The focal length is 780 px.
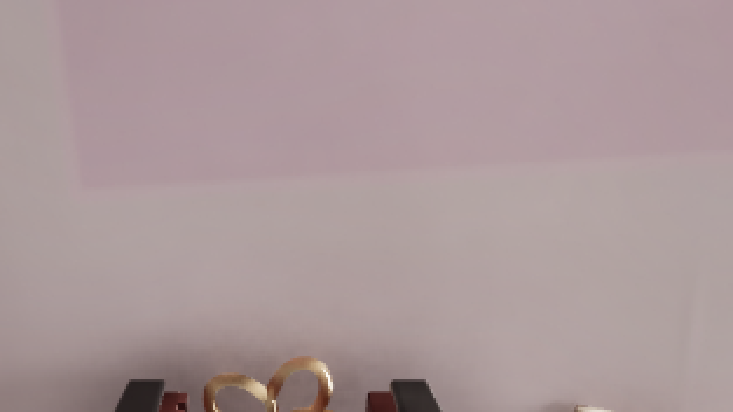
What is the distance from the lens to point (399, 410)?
0.298 feet

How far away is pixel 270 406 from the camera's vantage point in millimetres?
94

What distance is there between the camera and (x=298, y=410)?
0.312 feet

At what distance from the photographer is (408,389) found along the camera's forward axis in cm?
9.5

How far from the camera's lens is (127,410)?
8.6cm

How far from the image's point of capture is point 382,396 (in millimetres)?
95
